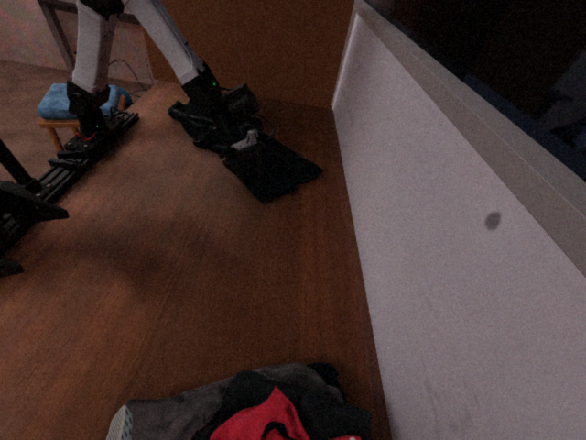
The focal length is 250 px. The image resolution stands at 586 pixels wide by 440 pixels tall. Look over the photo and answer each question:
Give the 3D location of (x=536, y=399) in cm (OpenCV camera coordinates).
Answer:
(19.6, 14.4, 20.5)

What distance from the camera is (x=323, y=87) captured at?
1.15 metres

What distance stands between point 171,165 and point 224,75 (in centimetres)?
60.5

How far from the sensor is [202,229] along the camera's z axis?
61.4 centimetres

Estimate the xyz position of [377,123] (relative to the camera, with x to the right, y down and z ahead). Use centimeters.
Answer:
(20.8, -23.7, 62.4)

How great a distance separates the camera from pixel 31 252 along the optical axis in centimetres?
50.9

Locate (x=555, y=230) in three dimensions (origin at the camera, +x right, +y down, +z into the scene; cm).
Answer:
(21.3, 0.9, 20.6)

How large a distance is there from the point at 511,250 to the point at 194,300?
48.9cm

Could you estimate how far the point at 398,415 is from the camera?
0.39 meters

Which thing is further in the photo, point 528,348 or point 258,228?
point 258,228

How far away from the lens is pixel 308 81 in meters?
1.13

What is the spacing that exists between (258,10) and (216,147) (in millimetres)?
585

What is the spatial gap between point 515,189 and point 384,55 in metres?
0.55

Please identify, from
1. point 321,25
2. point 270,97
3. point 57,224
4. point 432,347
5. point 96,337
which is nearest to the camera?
point 432,347

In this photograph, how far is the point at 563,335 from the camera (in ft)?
0.63

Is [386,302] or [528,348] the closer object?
[528,348]

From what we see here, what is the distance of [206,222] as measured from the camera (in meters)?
0.63

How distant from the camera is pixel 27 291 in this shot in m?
0.46

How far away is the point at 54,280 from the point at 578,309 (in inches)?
28.43

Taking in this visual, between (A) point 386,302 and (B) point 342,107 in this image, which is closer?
(A) point 386,302

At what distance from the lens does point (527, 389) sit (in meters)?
0.21

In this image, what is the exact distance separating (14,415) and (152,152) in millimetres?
648

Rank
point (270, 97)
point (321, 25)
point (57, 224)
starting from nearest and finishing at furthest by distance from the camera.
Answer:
point (57, 224) → point (321, 25) → point (270, 97)
